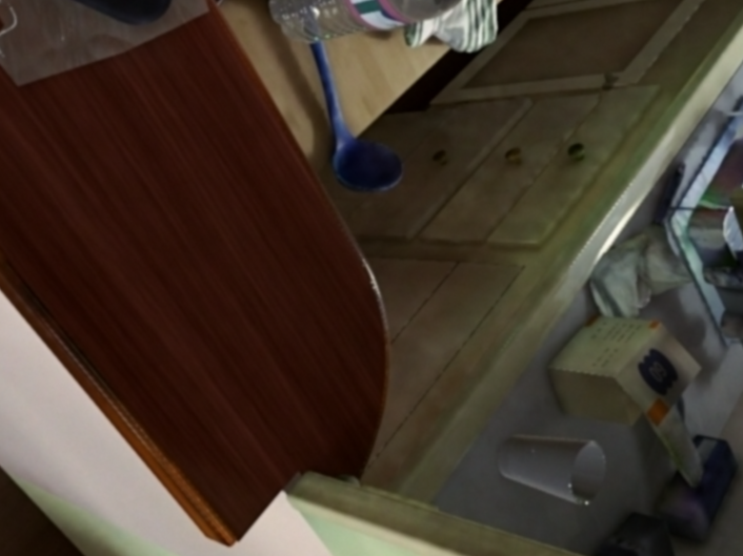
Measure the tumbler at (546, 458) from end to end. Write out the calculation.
Actual size: about 14.0 cm
Opposite edges: (503, 444), (603, 478)
Apparent size = sqrt((603 - 503)^2 + (478 - 444)^2) = 106 px
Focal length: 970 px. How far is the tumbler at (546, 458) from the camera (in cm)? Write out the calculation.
Distance from the camera = focal length * actual size / apparent size = 970 * 14.0 / 106 = 128.1 cm
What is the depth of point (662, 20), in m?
2.071
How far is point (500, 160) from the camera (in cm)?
185.1
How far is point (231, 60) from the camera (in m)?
0.803
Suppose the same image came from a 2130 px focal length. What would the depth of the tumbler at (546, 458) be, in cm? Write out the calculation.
Distance from the camera = focal length * actual size / apparent size = 2130 * 14.0 / 106 = 281.3 cm
